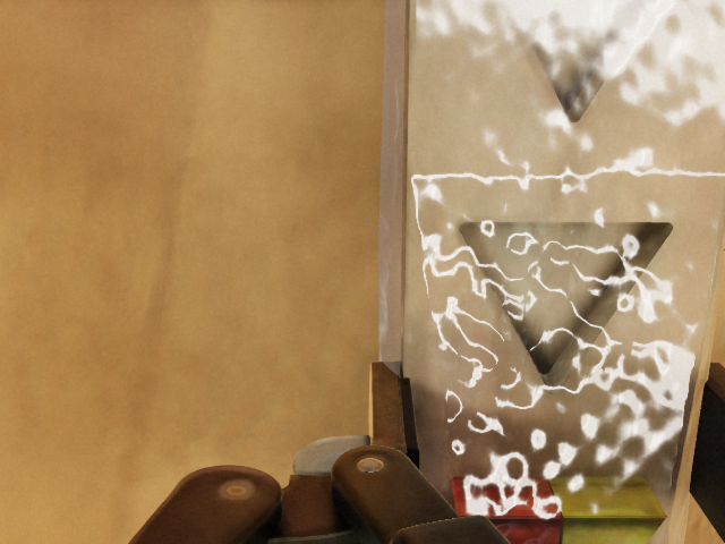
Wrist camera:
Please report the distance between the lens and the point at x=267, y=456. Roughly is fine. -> About 22 centimetres
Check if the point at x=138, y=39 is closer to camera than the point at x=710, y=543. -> Yes
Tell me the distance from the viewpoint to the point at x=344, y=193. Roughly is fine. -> About 20 centimetres
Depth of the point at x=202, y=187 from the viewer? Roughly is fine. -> About 20 centimetres
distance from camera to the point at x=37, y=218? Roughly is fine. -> About 20 centimetres
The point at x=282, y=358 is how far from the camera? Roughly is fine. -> About 21 centimetres
